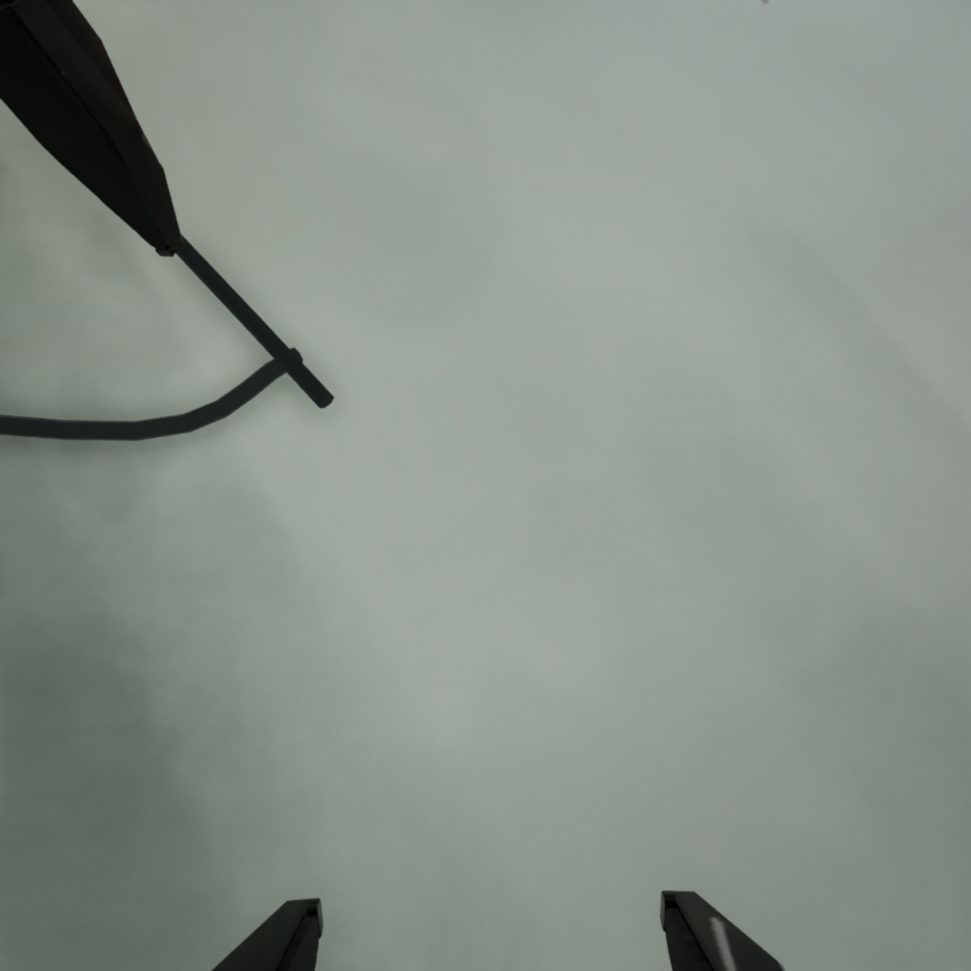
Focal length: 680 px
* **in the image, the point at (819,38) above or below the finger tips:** above
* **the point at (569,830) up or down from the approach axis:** down
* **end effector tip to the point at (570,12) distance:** 0.351 meters
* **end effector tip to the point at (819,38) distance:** 0.398 meters
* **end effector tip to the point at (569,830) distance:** 0.086 meters
